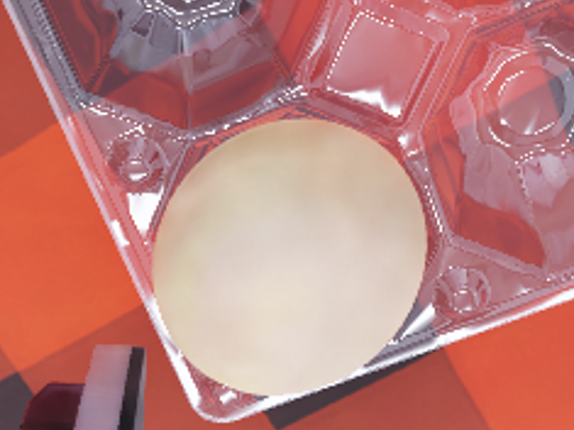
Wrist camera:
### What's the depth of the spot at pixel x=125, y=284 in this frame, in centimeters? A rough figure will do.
25 cm

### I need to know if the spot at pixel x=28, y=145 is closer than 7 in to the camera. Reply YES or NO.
NO

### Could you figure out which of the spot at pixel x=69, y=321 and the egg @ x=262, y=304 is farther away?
The spot at pixel x=69, y=321

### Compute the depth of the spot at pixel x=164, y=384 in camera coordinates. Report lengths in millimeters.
261 mm

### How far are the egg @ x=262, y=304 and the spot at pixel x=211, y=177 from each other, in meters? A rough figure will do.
0.03 m

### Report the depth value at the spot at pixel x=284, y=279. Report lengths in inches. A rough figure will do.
7 in

